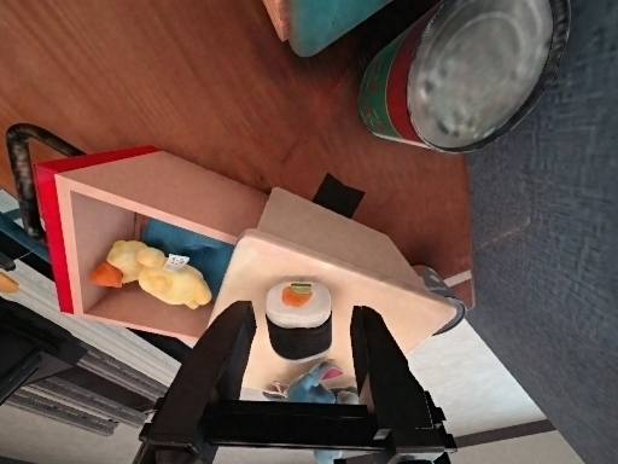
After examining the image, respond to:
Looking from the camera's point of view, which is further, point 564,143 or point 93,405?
point 93,405

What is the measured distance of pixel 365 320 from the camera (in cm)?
8.7

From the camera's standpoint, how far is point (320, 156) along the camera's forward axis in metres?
0.171

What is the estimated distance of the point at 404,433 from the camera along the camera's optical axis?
56mm

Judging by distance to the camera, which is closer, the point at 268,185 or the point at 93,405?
the point at 268,185

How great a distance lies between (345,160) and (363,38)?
0.263 ft

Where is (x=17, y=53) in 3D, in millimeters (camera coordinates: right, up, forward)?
(-196, 120, 131)

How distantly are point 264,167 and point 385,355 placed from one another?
6.31 inches

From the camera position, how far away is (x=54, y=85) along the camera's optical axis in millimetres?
140

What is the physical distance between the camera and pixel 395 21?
13.1cm

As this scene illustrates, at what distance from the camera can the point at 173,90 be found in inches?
5.67

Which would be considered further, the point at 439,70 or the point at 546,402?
the point at 546,402

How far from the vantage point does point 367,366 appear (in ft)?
0.231

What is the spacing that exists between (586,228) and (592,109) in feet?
0.220

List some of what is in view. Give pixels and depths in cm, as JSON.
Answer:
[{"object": "drawer", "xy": [174, 186], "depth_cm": 12.7}, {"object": "sushi", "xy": [295, 311], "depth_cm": 8.7}, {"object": "yellow plush toy", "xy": [176, 286], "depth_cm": 13.7}]

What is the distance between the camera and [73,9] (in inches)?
4.81

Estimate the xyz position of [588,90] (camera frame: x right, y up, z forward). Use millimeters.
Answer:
(129, 66, 90)

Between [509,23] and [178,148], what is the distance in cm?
20.8
